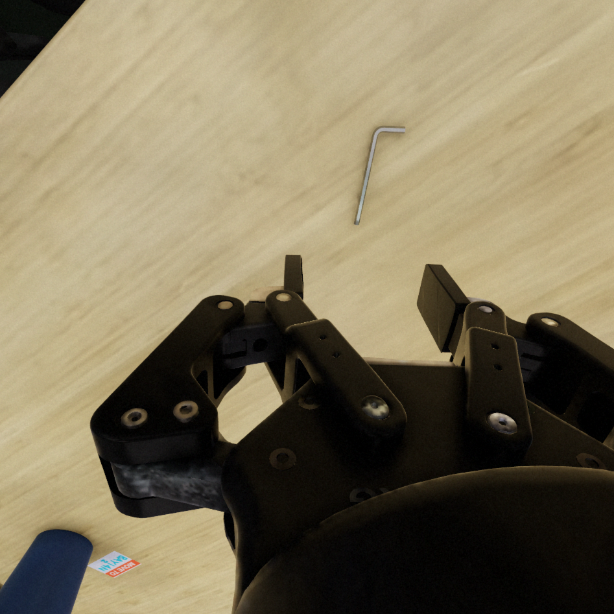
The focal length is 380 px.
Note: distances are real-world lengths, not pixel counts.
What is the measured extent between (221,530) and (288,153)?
0.39m

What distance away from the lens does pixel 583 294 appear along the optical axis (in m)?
0.27

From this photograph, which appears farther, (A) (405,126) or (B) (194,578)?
(B) (194,578)

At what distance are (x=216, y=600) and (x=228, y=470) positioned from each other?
0.56 metres

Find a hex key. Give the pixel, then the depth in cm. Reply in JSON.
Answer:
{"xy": [393, 129], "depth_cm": 20.7}

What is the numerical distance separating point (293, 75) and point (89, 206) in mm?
141

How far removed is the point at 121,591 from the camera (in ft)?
1.58

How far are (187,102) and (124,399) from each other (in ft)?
0.58

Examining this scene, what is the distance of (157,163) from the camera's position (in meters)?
0.22

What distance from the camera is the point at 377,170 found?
0.22 meters

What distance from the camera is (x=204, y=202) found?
0.754ft

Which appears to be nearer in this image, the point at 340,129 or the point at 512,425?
the point at 512,425

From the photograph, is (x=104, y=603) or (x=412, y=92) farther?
(x=104, y=603)

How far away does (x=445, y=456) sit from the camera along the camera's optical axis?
0.245 ft

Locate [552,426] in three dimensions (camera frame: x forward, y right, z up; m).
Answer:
(0.084, 0.054, -0.026)

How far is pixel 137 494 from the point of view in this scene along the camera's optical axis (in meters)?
0.08

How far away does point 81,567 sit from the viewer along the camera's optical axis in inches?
15.63

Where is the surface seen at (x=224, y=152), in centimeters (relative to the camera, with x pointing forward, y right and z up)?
(21.5, -4.7, 8.7)
